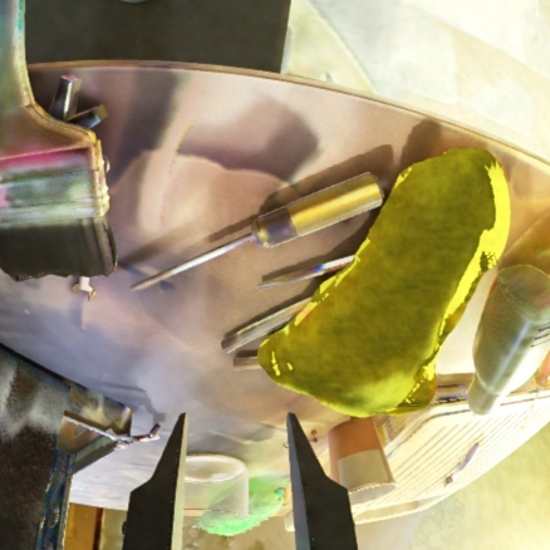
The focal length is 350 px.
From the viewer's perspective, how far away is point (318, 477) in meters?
0.09

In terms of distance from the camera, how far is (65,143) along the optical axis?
0.13 meters

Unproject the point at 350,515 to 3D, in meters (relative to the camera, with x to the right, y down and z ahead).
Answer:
(0.023, 0.065, 0.080)

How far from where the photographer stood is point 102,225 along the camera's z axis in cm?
15.7

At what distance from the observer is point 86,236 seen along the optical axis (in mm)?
156

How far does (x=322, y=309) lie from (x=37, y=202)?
17.1 centimetres

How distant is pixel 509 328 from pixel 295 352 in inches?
6.24

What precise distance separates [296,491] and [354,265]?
5.28 inches

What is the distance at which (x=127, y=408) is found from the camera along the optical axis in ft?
0.98

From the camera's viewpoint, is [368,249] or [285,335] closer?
[368,249]

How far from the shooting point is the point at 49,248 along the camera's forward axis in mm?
157

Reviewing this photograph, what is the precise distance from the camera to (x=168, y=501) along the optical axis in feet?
0.26

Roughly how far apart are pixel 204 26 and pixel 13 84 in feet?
1.80

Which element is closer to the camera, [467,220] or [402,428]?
[467,220]

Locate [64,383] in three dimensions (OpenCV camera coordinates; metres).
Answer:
(-0.181, 0.096, 0.257)

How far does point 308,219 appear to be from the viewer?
0.583ft

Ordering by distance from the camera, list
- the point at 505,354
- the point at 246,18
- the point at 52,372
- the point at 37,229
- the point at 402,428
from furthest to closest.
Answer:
the point at 246,18 → the point at 402,428 → the point at 52,372 → the point at 505,354 → the point at 37,229
